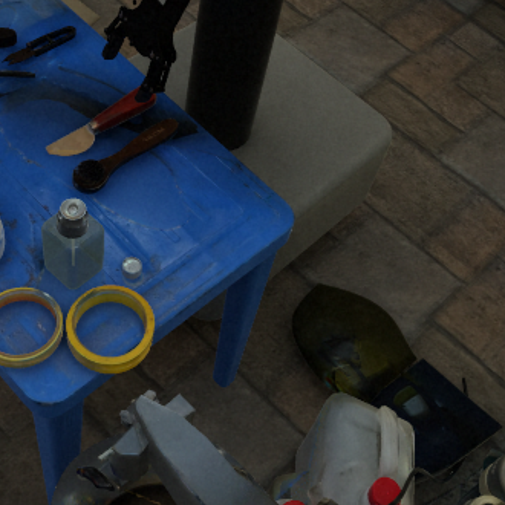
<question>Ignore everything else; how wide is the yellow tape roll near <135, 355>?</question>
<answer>0.10 meters</answer>
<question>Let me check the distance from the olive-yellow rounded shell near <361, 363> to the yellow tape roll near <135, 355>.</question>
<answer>0.69 meters</answer>
